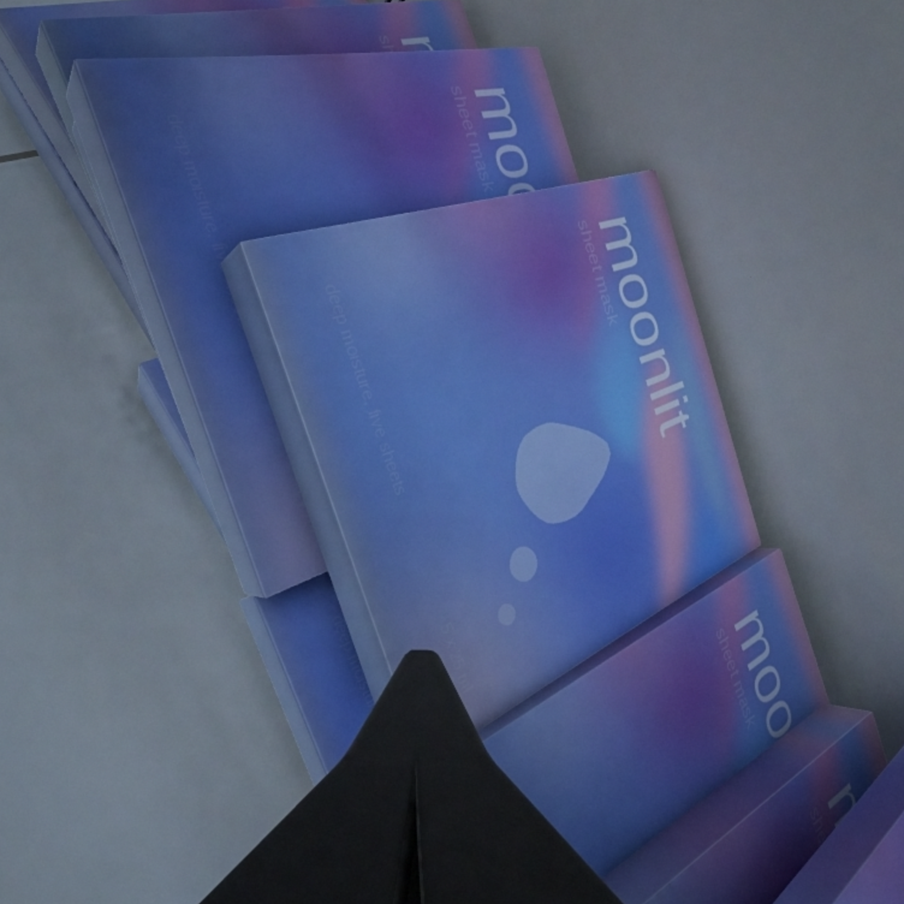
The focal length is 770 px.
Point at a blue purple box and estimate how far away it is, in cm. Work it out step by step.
Location: (554, 462)
Opposite edges: (436, 208), (566, 671)
Span in the image = sqrt((566 - 436)^2 + (671 - 208)^2) = 481 px
Actual span: about 14.2 cm
Distance = focal length * actual span / span in the image = 770 * 14.2 / 481 = 22.7 cm
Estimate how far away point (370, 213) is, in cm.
23.1
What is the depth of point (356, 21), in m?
0.278
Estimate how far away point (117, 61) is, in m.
0.195
